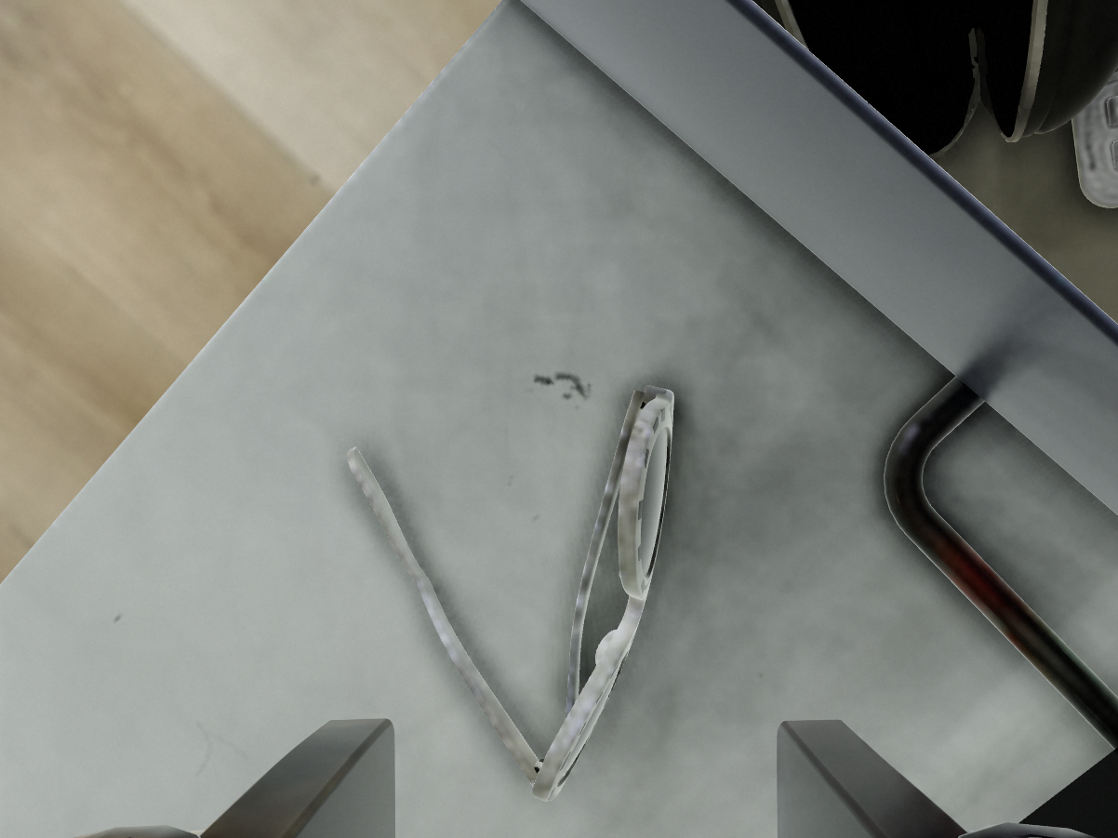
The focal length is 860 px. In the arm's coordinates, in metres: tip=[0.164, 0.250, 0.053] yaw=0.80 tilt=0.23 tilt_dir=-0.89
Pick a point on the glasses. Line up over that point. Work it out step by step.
Glasses: at (648, 406)
Spot straight below the gripper: (606, 494)
Offset right in the picture ≈ 0.011 m
Offset up in the picture ≈ 0.027 m
Picture right, in the arm's axes = (cos(yaw), sin(yaw)) = (cos(0.80), sin(0.80)) = (0.697, 0.717)
Picture up, in the arm's axes = (-sin(yaw), cos(yaw)) = (-0.717, 0.697)
Move = offset right × picture right + offset up × picture up = 0.011 × (0.697, 0.717) + 0.027 × (-0.717, 0.697) = (-0.012, 0.027) m
New position = tip + move = (0.164, 0.250) + (-0.012, 0.027) = (0.152, 0.277) m
Distance to move = √((-0.012)² + 0.027²) = 0.030 m
Lined up before moving (within 0.02 m)? 0.030 ≥ 0.02, so no
